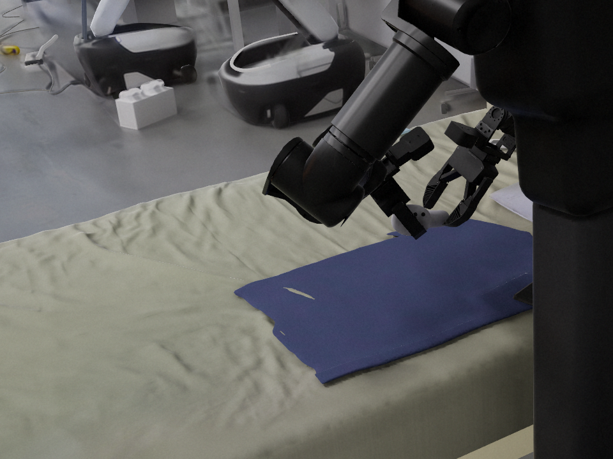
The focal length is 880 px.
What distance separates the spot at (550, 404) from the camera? 4.8 ft
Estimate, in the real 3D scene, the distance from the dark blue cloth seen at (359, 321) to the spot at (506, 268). 1.2 ft
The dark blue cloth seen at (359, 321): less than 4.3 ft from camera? no
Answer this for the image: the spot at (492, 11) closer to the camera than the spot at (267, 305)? yes
